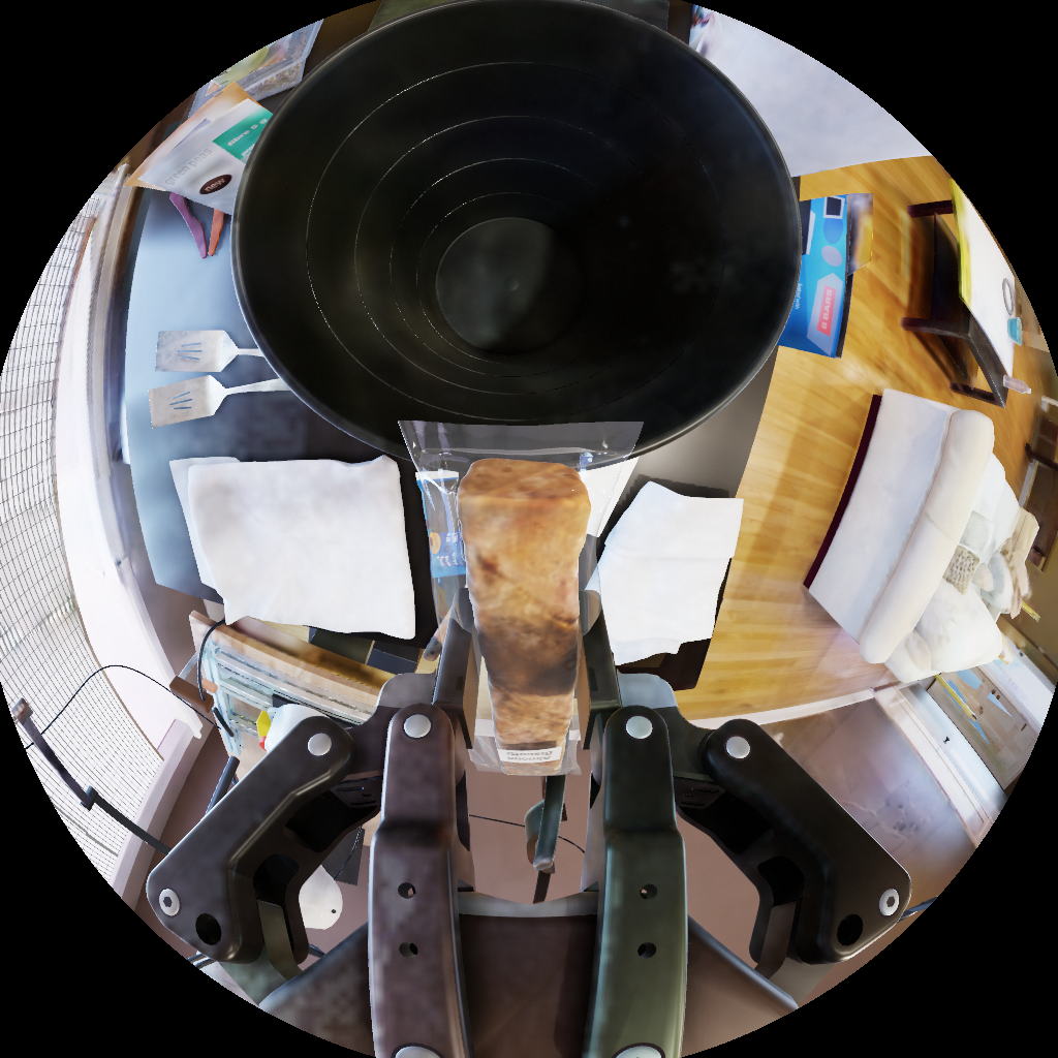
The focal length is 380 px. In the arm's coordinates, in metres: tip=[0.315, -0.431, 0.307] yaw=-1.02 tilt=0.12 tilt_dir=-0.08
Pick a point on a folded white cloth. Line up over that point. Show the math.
Folded white cloth: pixel (657, 574)
Spot straight below the gripper: (506, 421)
Error right in the image ≈ 0.193 m
Error up in the image ≈ -0.190 m
Image right, in the arm's axes = (cos(yaw), sin(yaw)) = (cos(-1.02), sin(-1.02)) = (0.523, -0.852)
Image up, in the arm's axes = (-sin(yaw), cos(yaw)) = (0.852, 0.523)
Move = error right * image right + error up * image up = 0.193 * (0.523, -0.852) + (-0.190) * (0.852, 0.523) = (-0.061, -0.264) m
Target = tip + move = (0.315, -0.431) + (-0.061, -0.264) = (0.254, -0.695) m
Distance to move = sqrt((-0.061)^2 + (-0.264)^2) = 0.271 m
Already lined up (within 0.02 m)? 0.271 >= 0.02, so no
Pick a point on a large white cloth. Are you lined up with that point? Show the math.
Large white cloth: pixel (332, 552)
Spot straight below the gripper: (506, 421)
Error right in the image ≈ -0.232 m
Error up in the image ≈ -0.152 m
Image right, in the arm's axes = (cos(yaw), sin(yaw)) = (cos(-1.02), sin(-1.02)) = (0.523, -0.852)
Image up, in the arm's axes = (-sin(yaw), cos(yaw)) = (0.852, 0.523)
Move = error right * image right + error up * image up = -0.232 * (0.523, -0.852) + (-0.152) * (0.852, 0.523) = (-0.251, 0.118) m
Target = tip + move = (0.315, -0.431) + (-0.251, 0.118) = (0.064, -0.313) m
Distance to move = sqrt((-0.251)^2 + 0.118^2) = 0.277 m
Lined up (within 0.02 m)? 0.277 >= 0.02, so no
